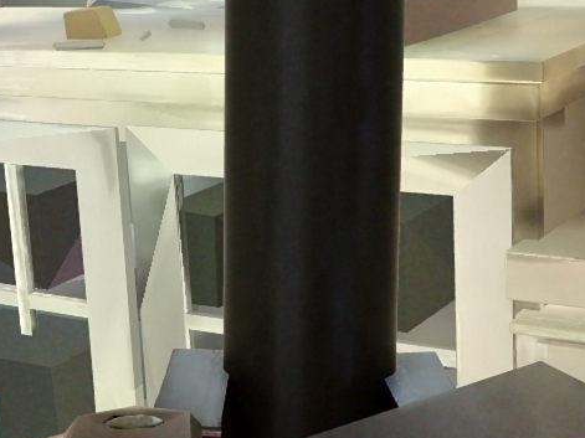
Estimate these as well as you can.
From the viewpoint of this photo, pixel <429, 27> is 1.773 m away.
Checking pixel <190, 426> against pixel <369, 46>, the farther from the camera turns out to be pixel <369, 46>.
From the lens, pixel <389, 122> is about 0.149 m away.
The distance between the camera and pixel <230, 421> comes out to 0.154 m.
